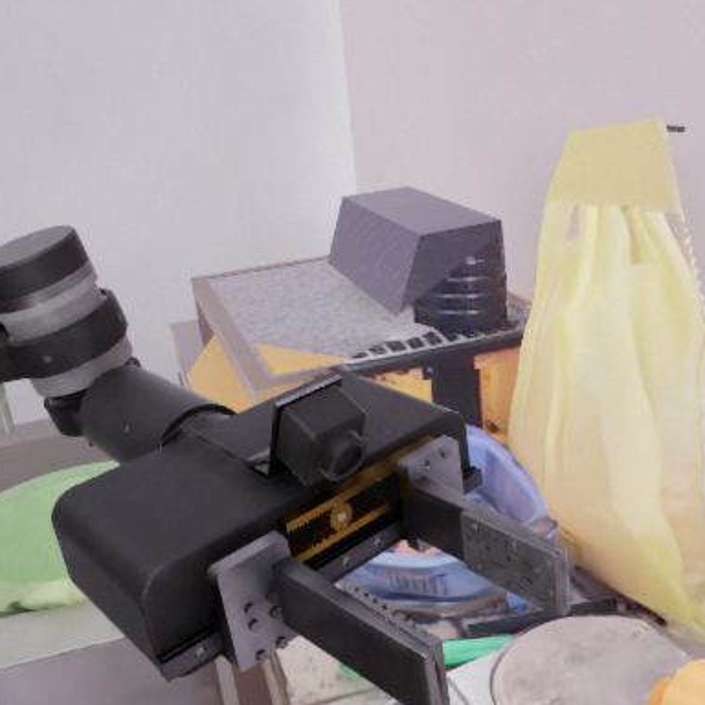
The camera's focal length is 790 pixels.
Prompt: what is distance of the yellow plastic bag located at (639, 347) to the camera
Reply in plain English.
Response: Approximately 59.9 cm.

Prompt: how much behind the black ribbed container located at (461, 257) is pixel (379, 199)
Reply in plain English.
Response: by 16.1 cm

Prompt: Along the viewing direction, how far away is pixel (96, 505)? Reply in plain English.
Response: Somewhere near 27.8 cm.

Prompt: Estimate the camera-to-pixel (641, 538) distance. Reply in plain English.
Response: Roughly 59.1 cm from the viewpoint.

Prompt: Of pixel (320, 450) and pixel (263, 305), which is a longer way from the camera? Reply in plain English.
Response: It's pixel (263, 305).

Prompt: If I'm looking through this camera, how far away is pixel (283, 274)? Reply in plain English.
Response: Its depth is about 113.7 cm.

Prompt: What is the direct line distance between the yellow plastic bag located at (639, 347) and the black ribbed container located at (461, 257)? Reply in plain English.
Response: Around 26.3 cm.

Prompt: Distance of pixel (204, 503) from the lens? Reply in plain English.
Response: 27.0 cm from the camera.

